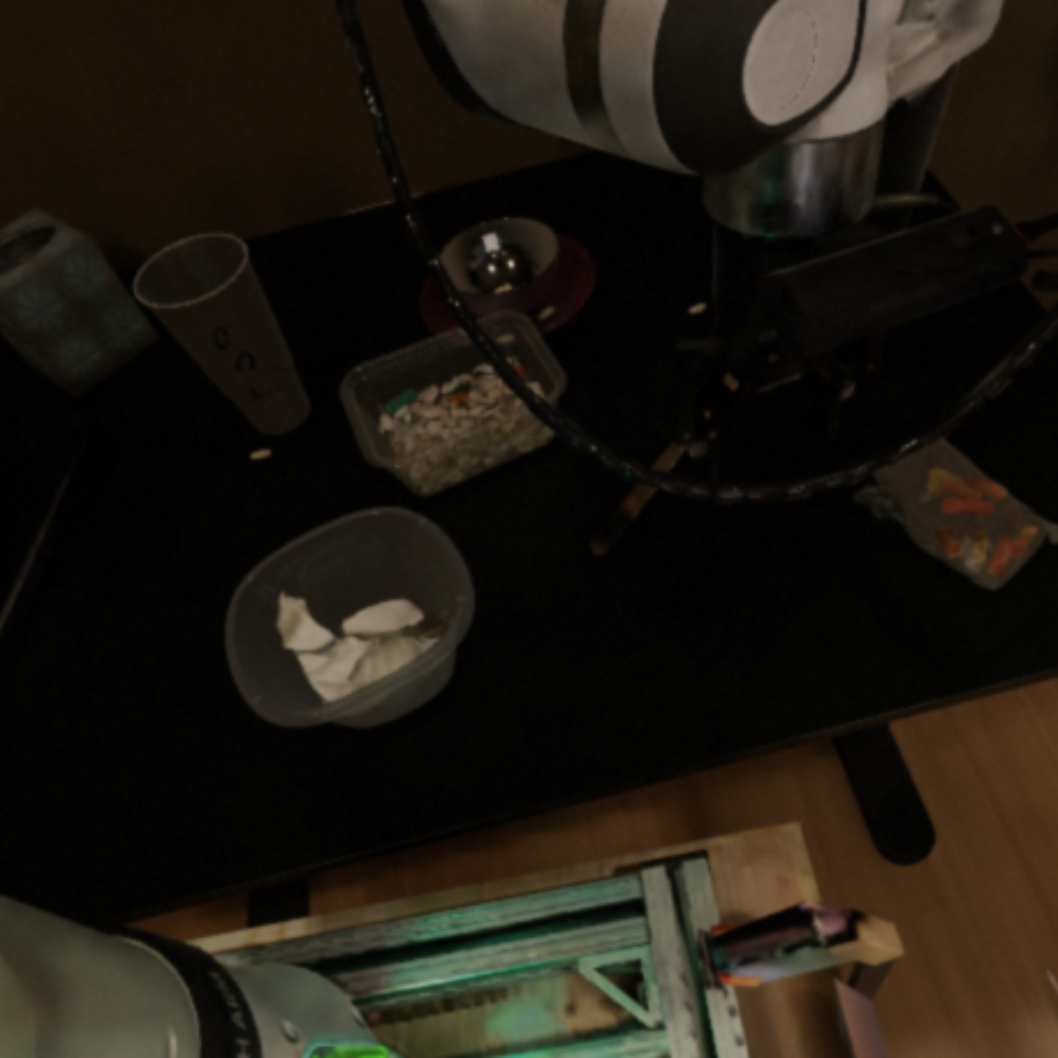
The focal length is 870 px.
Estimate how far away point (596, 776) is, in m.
0.606
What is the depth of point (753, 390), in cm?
51.2
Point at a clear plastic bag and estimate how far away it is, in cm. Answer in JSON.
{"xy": [961, 524], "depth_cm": 64.9}
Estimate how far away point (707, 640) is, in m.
0.656
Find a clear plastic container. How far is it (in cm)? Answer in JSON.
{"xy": [406, 373], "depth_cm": 79.8}
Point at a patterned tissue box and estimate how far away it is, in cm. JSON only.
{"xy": [79, 329], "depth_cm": 90.1}
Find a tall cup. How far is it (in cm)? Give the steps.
Position in the image: (228, 311)
Edge pixels: (199, 365), (268, 302)
Size in the image = sqrt((268 - 199)^2 + (365 - 302)^2) = 93 px
True size: about 8.2 cm
Distance from the camera = focal length * true size / size in the image = 870 * 8.2 / 93 = 76.7 cm
